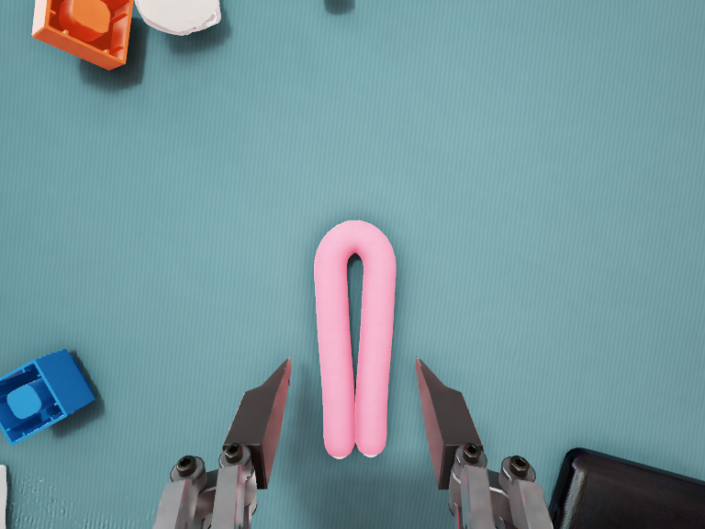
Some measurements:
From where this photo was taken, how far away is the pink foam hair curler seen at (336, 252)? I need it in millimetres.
In this image, the depth of the pink foam hair curler seen at (336, 252) is roughly 178mm.
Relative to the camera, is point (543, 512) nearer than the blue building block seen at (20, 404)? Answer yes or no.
Yes
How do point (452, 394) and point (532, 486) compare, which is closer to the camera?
Looking at point (452, 394) and point (532, 486), the camera sits closer to point (532, 486).
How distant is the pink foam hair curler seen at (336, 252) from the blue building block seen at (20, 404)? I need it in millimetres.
Measured point to point, the blue building block seen at (20, 404) and the pink foam hair curler seen at (336, 252) are 170mm apart.
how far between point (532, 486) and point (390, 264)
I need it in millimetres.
The real-world distance between point (532, 486) and point (390, 264) is approximately 108mm.
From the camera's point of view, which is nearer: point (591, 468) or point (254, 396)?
For point (591, 468) versus point (254, 396), closer to the camera is point (254, 396).
